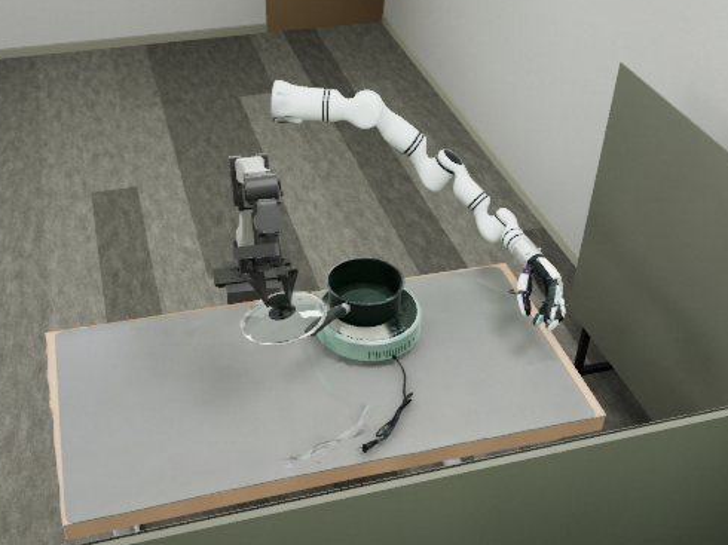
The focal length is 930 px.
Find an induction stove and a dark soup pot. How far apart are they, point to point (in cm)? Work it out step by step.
Induction stove: pixel (403, 330), depth ~ 222.7 cm
Dark soup pot: pixel (364, 282), depth ~ 236.5 cm
Offset across the image ~ 14.2 cm
Depth offset = 236.5 - 222.7 = 13.8 cm
Straight-line distance = sqrt(offset across the image**2 + depth offset**2) = sqrt(14.2**2 + 13.8**2) = 19.8 cm
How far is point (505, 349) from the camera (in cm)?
229.1
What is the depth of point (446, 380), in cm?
220.1
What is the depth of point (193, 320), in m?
2.368
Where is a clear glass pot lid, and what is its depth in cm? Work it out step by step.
Position in the image: (291, 328)
Opposite edges: (240, 322), (326, 314)
Span in pixels = sqrt((326 - 240)**2 + (322 - 314)**2) = 86 px
True span ~ 19.1 cm
Distance from the camera = focal length * true span / span in pixels = 930 * 19.1 / 86 = 206.5 cm
